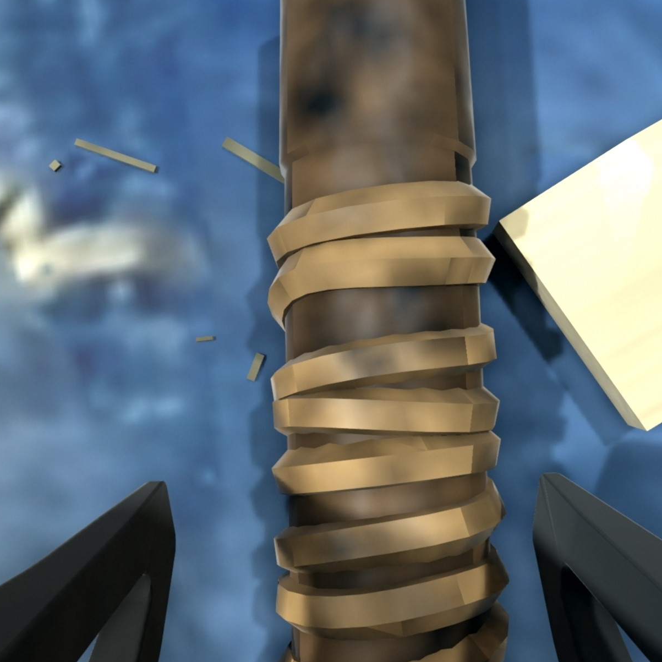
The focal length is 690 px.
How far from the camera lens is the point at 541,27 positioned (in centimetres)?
15.2

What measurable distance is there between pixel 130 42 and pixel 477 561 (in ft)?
0.429

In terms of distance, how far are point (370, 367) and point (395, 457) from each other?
1.4 cm

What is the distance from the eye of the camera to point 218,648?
14.2cm

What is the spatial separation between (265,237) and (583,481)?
3.33 inches

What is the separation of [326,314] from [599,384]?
66 millimetres

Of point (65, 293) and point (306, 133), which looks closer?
point (306, 133)

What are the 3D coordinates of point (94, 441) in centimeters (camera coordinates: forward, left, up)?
(14.8, 5.0, -2.3)

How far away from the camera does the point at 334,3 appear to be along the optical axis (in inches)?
4.61

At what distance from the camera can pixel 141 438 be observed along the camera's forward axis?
147 mm

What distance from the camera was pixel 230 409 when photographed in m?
0.147

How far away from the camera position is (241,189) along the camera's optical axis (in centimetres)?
15.1

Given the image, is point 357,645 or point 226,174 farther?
point 226,174

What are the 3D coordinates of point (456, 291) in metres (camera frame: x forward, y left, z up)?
(0.115, -0.021, 0.007)

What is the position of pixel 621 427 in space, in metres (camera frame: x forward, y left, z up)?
(0.143, -0.061, -0.020)

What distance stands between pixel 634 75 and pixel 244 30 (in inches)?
3.39

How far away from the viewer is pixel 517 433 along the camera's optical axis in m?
0.144

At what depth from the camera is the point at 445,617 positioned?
0.106m

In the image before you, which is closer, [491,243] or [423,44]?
[423,44]

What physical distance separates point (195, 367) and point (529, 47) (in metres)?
0.101

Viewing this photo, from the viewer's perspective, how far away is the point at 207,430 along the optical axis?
5.78 inches
